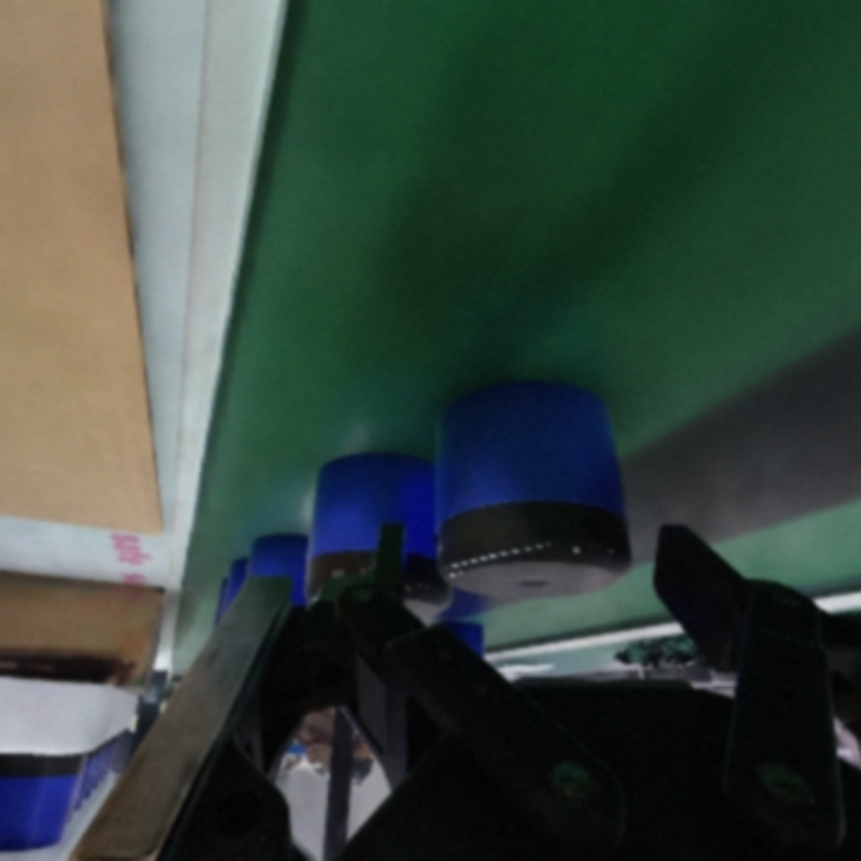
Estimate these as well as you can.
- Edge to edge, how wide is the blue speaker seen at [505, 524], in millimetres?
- 55mm.
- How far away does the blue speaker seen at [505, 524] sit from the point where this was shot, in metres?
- 0.144m.
